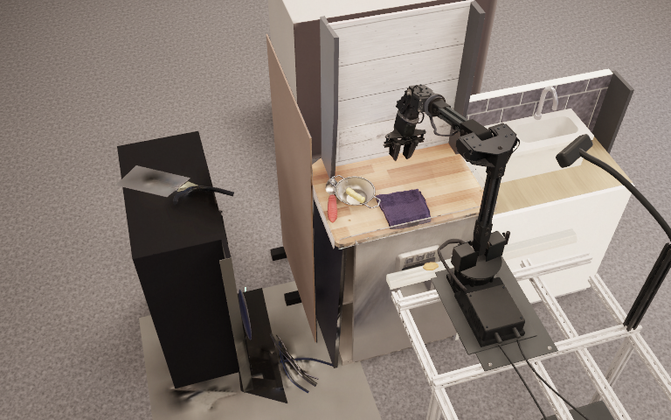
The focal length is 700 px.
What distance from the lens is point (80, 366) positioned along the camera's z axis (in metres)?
2.070

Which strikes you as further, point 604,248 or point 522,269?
point 604,248

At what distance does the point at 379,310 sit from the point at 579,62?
181.0 cm

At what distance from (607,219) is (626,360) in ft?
1.844

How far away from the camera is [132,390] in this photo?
2016 mm

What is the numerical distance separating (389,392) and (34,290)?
3.852 ft

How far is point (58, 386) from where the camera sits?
2.025 metres

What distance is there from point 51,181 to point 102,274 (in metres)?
0.517

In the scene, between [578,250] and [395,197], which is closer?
[395,197]

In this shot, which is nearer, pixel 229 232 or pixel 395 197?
pixel 395 197

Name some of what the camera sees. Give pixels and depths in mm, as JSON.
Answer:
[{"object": "purple cloth", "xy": [396, 204], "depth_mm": 1679}, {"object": "spoon", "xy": [328, 186], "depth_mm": 1730}, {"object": "silver metal container", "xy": [356, 183], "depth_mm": 1721}]

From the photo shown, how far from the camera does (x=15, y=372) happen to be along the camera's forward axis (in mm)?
2056

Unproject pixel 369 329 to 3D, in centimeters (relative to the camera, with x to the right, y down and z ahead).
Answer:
(9.3, 33.0, 194.5)

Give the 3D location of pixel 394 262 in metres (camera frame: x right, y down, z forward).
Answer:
(0.147, 0.130, 1.755)

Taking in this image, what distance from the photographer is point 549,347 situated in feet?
4.639

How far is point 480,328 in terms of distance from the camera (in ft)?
4.580

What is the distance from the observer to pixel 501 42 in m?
3.221

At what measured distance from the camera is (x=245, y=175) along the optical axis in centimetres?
262.1
